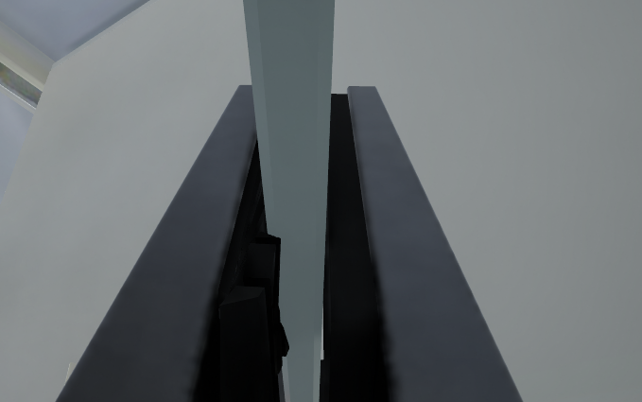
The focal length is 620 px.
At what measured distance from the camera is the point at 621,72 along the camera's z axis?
0.251 m

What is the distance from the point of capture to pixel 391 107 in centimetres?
31.6

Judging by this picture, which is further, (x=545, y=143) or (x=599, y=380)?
(x=545, y=143)

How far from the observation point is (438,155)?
0.928 ft

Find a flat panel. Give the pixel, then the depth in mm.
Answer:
(296, 132), 38 mm

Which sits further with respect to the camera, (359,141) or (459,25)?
(459,25)

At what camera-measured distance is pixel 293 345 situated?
66 millimetres

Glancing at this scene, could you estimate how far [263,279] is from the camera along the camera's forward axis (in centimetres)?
4.4

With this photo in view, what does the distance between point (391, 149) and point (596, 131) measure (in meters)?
0.210

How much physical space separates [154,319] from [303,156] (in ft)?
0.045

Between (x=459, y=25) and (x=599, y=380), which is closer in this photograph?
(x=599, y=380)

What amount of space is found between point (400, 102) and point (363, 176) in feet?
0.868

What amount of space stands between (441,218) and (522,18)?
109 millimetres

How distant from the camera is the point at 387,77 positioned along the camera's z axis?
1.080 feet

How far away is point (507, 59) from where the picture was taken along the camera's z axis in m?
0.288

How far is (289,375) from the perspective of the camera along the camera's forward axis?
7.3 cm

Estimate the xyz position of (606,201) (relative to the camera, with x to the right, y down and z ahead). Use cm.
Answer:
(10.4, 0.0, 22.8)

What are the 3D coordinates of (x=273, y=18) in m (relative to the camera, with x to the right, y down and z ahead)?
(-0.002, -0.009, 0.031)
